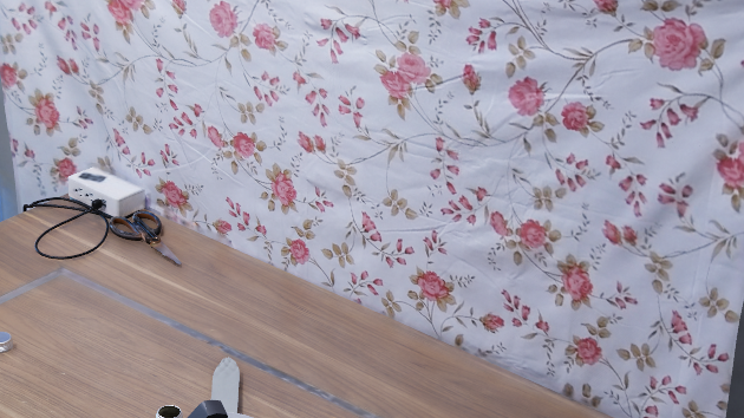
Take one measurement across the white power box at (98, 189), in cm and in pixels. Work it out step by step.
Actual span ≈ 15.5 cm
Opposite edges: (68, 176), (141, 208)
Apparent span = √((141 - 68)² + (208 - 176)²) = 80 px
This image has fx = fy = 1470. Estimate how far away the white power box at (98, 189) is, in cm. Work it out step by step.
Distance = focal length · actual span / apparent span = 1470 · 15.5 / 80 = 284.8 cm
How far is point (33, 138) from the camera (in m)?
2.974
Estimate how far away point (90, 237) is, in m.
2.780
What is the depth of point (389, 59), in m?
2.438
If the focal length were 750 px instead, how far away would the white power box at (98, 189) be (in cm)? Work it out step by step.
Distance = focal length · actual span / apparent span = 750 · 15.5 / 80 = 145.3 cm
